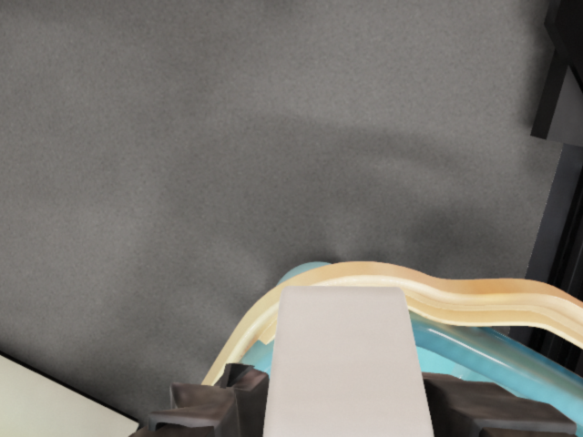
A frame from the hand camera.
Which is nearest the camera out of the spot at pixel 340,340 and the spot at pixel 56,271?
spot at pixel 340,340

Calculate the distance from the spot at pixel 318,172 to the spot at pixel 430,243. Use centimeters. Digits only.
7.3

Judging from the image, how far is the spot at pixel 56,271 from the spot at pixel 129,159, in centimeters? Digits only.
6.9

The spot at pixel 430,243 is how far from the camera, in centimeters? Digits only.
29.6

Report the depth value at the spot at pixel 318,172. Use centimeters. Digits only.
28.1

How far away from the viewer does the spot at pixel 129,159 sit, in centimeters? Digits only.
27.2

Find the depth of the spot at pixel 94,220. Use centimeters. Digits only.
27.9

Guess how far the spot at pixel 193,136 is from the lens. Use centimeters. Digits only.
27.1

